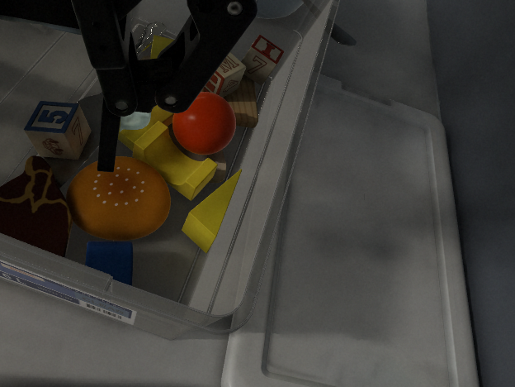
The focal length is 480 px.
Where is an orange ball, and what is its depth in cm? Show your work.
Location: (198, 136)
Edge pixels: (181, 145), (230, 105)
Apparent size = sqrt((230 - 181)**2 + (145 - 105)**2) = 63 px
Real size ~ 5.0 cm
Distance from the camera = focal length * real size / apparent size = 480 * 5.0 / 63 = 38.1 cm
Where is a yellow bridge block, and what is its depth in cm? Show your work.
Location: (188, 177)
Edge pixels: (142, 135), (206, 184)
Apparent size = sqrt((206 - 142)**2 + (184 - 135)**2) = 81 px
Real size ~ 6.2 cm
Distance from the camera = focal length * real size / apparent size = 480 * 6.2 / 81 = 36.7 cm
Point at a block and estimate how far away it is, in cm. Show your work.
Location: (70, 135)
Edge pixels: (24, 127), (90, 132)
Apparent size = sqrt((90 - 24)**2 + (132 - 127)**2) = 66 px
Real size ~ 4.7 cm
Distance from the camera = focal length * real size / apparent size = 480 * 4.7 / 66 = 34.2 cm
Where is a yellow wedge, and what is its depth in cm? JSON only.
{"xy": [200, 217], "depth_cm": 34.7}
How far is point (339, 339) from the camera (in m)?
0.356
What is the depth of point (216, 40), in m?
0.174
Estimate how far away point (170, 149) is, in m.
0.395
